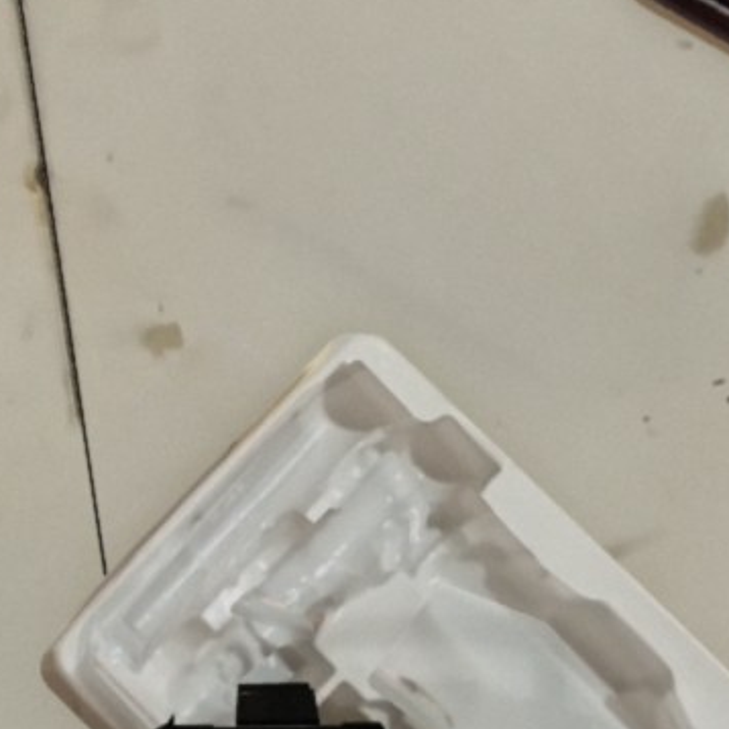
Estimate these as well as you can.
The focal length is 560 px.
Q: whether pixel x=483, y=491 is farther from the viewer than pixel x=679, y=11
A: no
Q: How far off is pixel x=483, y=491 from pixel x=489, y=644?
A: 65 millimeters
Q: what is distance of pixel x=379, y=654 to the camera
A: 191 millimeters
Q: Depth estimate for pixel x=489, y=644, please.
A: 212 millimeters
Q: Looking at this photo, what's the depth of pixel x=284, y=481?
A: 198 millimeters
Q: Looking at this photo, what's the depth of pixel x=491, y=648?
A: 212 millimeters
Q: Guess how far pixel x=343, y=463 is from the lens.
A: 190 millimeters
